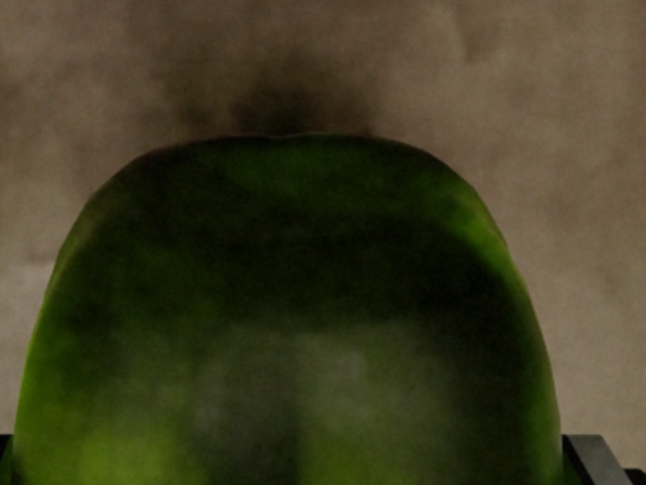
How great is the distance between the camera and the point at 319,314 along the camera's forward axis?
0.139 metres

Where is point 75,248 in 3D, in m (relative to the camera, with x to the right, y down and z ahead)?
(-0.034, 0.001, 0.156)

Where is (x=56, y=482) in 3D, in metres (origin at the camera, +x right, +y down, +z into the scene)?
(-0.034, 0.030, 0.145)

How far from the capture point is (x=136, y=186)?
0.537 feet

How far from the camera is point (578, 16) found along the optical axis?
0.822 feet

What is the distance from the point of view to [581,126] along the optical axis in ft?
0.849

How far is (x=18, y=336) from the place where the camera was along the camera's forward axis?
0.270 meters

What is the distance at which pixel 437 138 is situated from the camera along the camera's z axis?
258 mm

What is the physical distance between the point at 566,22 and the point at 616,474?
0.391 ft

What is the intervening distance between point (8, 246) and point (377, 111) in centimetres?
8.8

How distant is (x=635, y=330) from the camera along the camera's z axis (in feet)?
0.907

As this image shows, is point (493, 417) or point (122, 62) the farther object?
point (122, 62)

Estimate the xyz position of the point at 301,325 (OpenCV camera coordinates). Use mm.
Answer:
(-3, 10, 139)

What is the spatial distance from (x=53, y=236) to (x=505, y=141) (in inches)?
4.06

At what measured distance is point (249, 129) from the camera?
0.254m

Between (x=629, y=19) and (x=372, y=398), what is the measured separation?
144 millimetres

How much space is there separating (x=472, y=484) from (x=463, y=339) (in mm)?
17

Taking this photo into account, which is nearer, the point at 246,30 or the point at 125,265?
the point at 125,265

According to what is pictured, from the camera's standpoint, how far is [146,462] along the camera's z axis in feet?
0.453

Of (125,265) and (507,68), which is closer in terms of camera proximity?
(125,265)

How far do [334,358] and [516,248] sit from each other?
13.8 centimetres
